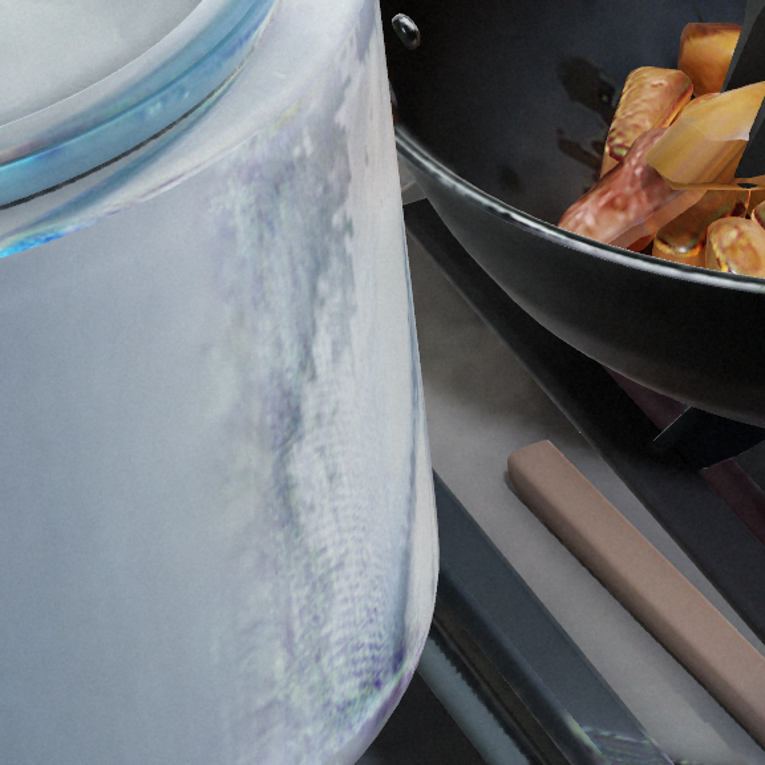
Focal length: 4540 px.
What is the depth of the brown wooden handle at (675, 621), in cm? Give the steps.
True span ≈ 1.6 cm
Opposite edges: (659, 638), (702, 596)
Apparent span = √((702 − 659)² + (638 − 596)²) = 60 px
Depth = focal length × true span / apparent span = 4540 × 1.6 / 60 = 121.1 cm
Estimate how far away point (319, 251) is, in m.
1.033
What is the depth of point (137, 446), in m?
1.005
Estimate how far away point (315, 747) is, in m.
1.086
